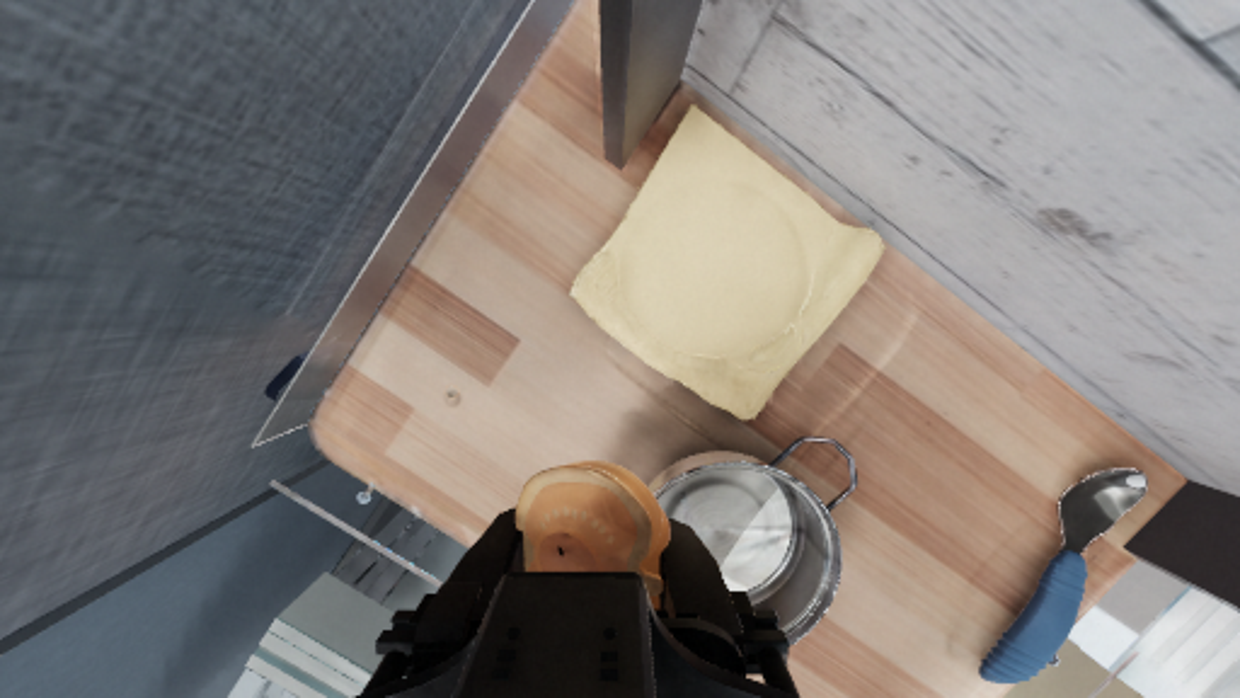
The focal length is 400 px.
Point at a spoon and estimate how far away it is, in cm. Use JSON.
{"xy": [1088, 502], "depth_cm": 20.5}
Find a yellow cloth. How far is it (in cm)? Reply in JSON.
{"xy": [771, 262], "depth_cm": 18.5}
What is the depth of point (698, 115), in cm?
17.5
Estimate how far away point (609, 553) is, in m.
0.115
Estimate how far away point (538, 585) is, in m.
0.073
